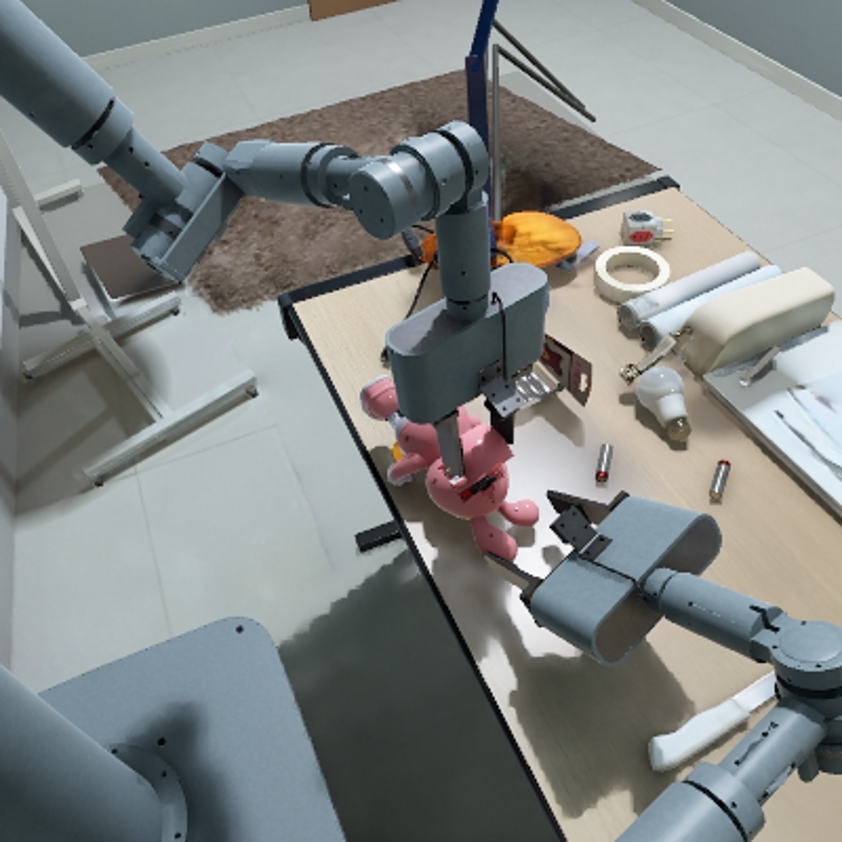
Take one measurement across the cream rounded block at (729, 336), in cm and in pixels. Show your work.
Actual span ≈ 10.8 cm
Endpoints: (704, 303), (757, 372)
Span in pixels = sqrt((757 - 704)^2 + (372 - 303)^2) = 87 px
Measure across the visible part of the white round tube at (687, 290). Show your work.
Actual span ≈ 22.1 cm
Endpoints: (619, 320), (759, 260)
Span in pixels = sqrt((759 - 619)^2 + (320 - 260)^2) = 152 px
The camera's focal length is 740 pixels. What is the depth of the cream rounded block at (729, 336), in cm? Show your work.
Depth = focal length * actual span / span in pixels = 740 * 10.8 / 87 = 91.9 cm
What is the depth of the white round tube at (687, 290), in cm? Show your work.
Depth = focal length * actual span / span in pixels = 740 * 22.1 / 152 = 107.6 cm
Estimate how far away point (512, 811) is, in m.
1.334
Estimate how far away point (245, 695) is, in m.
1.149
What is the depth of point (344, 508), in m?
1.782
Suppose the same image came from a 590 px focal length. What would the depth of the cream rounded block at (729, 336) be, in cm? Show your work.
Depth = focal length * actual span / span in pixels = 590 * 10.8 / 87 = 73.2 cm
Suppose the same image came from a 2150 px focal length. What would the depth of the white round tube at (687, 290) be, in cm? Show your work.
Depth = focal length * actual span / span in pixels = 2150 * 22.1 / 152 = 312.6 cm
